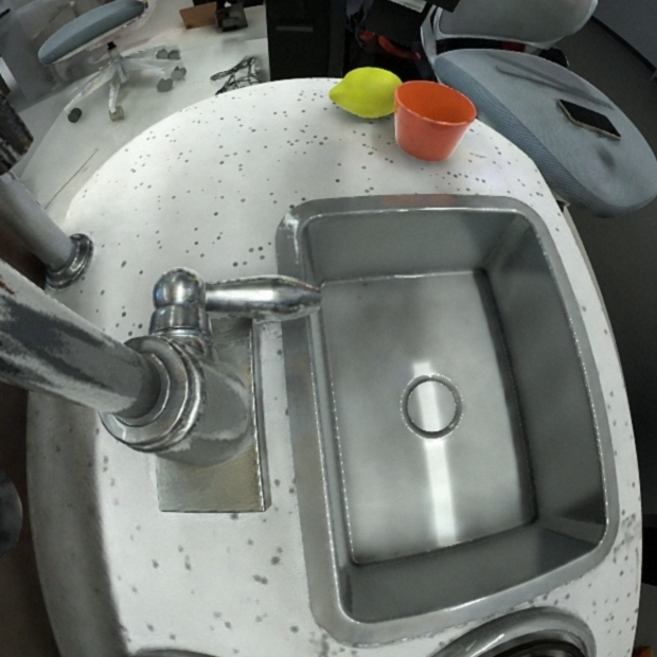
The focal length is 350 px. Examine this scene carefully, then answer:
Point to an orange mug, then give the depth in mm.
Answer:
(426,109), 221 mm

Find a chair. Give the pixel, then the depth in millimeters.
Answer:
[103, 22], 731 millimeters

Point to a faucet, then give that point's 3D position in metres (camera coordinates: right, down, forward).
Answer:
[95,372], at (-0.048, 0.009, 0.060)

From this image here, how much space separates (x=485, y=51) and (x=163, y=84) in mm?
1398

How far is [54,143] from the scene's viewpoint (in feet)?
3.58

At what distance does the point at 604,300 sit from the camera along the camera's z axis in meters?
0.81

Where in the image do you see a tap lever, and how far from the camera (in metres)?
(182, 291), 0.126 metres

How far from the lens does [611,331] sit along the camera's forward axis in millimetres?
776

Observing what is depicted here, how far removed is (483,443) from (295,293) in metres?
0.17

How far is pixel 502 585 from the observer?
12.9cm

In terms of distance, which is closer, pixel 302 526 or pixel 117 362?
pixel 117 362

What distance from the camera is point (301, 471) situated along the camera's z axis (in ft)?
0.50

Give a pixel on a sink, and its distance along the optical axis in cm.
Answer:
[450,311], 25.5 cm

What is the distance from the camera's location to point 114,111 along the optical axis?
1.04 m

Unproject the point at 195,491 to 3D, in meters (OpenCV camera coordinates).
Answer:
(-0.058, 0.071, 0.132)

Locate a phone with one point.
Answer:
(603, 126)

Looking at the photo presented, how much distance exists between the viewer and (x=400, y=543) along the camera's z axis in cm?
19.6

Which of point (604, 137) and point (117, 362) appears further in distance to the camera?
point (604, 137)

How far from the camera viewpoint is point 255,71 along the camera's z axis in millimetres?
1187

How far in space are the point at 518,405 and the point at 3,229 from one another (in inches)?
14.86

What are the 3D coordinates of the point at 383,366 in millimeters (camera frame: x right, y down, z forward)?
(38, 26, 240)

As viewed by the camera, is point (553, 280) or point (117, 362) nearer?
point (117, 362)

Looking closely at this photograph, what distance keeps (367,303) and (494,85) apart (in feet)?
1.63
